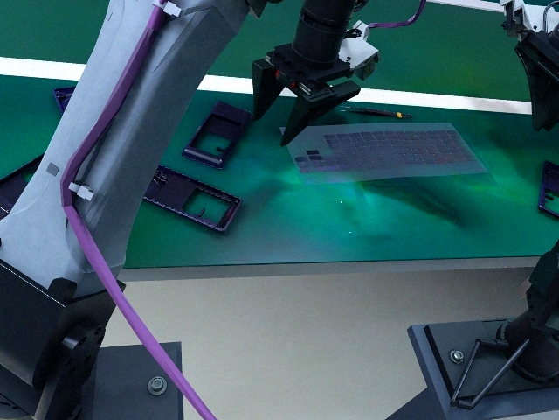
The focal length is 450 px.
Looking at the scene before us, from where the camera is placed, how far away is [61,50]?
2.176 feet

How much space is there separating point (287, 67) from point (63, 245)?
0.37 metres

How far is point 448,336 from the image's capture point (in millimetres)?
458

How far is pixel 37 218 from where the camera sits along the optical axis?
0.813 feet

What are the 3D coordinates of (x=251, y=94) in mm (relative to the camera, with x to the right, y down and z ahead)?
(-44, -176, 687)

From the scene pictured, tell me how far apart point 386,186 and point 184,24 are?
0.44m

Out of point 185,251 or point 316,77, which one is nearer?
point 185,251

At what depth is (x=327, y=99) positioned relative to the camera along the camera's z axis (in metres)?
0.54

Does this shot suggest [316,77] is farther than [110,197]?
Yes

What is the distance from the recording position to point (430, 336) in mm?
458

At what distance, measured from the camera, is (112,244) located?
26.9cm

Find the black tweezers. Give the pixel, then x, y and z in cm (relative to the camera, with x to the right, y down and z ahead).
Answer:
(389, 114), at (17.7, -15.4, 72.1)

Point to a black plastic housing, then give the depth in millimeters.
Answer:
[223, 122], 623 millimeters

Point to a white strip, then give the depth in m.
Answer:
(433, 99), 0.792 m

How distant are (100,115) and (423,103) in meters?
0.66

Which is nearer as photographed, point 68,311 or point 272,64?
point 68,311

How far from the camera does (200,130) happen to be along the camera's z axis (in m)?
0.60

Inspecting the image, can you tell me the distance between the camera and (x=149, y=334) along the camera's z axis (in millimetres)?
246

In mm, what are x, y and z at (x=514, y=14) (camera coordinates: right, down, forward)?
(335, -277, 636)

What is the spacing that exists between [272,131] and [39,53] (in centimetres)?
35.5
